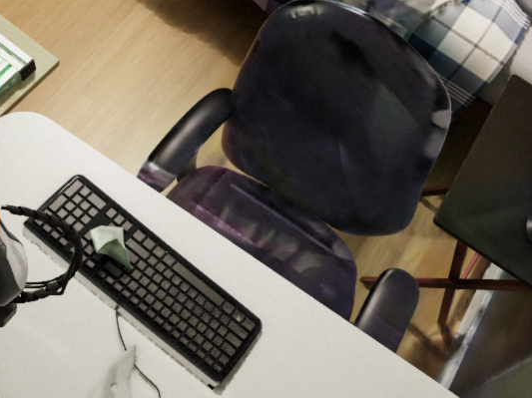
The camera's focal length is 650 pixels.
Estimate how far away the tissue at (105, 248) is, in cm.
110.5
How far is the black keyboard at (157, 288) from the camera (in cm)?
119.1
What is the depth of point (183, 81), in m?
2.166
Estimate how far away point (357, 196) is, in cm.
140.0
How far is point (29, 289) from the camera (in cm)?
115.4
